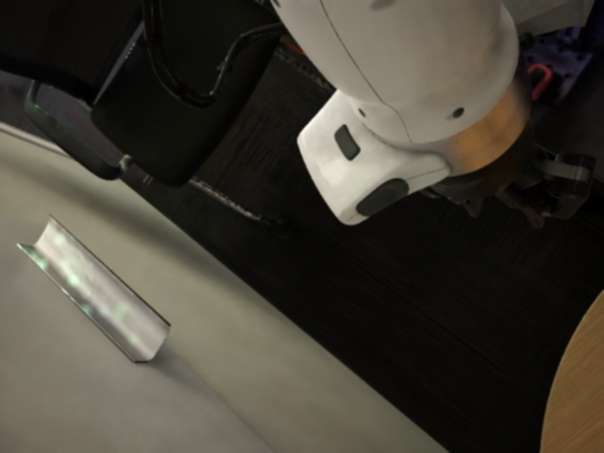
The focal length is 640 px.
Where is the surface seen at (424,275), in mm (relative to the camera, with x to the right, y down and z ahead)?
(312, 124, 1640)

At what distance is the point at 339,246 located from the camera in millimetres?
1769

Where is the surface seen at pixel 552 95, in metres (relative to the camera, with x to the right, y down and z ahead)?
(0.299, -0.156, 0.767)

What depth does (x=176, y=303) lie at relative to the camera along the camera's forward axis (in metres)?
1.242

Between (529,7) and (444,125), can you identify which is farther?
(529,7)

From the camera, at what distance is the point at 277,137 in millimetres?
1943

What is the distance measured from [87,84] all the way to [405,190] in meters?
1.568

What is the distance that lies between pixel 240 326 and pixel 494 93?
1.139m

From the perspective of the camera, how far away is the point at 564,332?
1459mm

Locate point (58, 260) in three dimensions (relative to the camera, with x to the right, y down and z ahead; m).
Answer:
(-0.367, 0.050, 0.969)

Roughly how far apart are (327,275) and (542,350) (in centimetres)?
58.4

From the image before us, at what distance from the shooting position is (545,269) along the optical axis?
1507mm

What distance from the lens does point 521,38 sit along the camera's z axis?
340 mm

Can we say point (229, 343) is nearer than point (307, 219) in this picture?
Yes

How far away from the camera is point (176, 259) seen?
1.606 meters

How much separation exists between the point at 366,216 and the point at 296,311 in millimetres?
1448

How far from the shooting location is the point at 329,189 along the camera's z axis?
0.356m

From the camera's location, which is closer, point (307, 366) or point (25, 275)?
point (25, 275)

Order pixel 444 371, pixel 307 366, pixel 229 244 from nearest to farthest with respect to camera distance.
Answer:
pixel 307 366 → pixel 444 371 → pixel 229 244

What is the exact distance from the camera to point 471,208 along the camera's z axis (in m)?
0.503

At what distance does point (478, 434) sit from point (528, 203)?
1193 millimetres

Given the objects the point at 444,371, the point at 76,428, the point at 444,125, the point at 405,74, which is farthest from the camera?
the point at 444,371

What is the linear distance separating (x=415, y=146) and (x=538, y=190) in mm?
173
